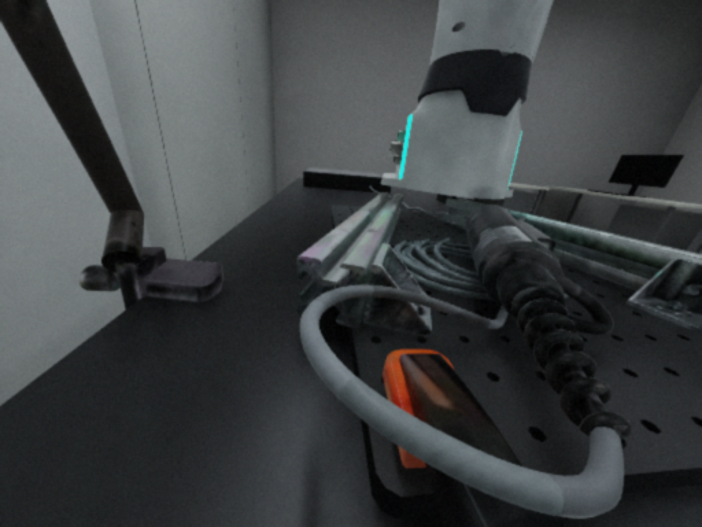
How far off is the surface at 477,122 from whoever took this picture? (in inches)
around 10.1 inches
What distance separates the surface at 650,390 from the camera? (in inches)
around 4.5 inches
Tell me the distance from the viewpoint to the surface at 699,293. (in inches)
around 6.9 inches
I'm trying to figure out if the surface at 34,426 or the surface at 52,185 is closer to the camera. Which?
the surface at 34,426
